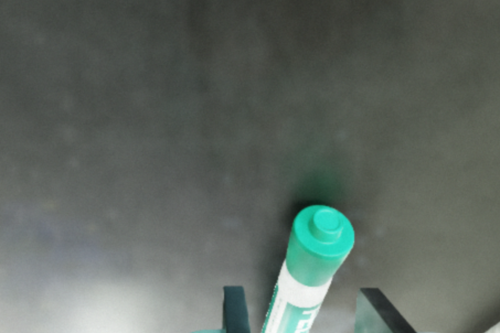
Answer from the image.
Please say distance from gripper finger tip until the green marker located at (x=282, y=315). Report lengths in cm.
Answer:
1.5
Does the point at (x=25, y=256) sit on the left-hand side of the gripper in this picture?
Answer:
yes
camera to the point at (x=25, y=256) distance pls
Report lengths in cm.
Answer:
18.2
